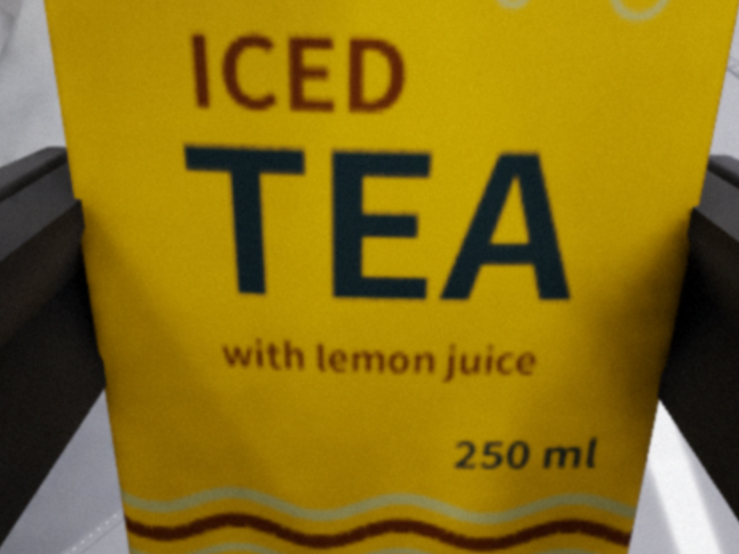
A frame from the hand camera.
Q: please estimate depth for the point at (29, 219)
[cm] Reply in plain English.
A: It's about 7.3 centimetres away.
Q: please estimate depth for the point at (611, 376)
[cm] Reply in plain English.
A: It's about 8.6 centimetres away.
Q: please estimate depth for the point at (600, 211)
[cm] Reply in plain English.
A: It's about 7.9 centimetres away.
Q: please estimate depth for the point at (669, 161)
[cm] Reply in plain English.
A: It's about 7.7 centimetres away.
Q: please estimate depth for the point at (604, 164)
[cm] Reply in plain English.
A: It's about 7.7 centimetres away.
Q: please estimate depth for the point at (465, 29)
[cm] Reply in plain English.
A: It's about 7.2 centimetres away.
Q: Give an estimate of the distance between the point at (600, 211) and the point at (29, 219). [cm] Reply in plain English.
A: Around 5.5 centimetres.
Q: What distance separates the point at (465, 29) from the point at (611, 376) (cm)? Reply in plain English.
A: That's roughly 4.0 centimetres.
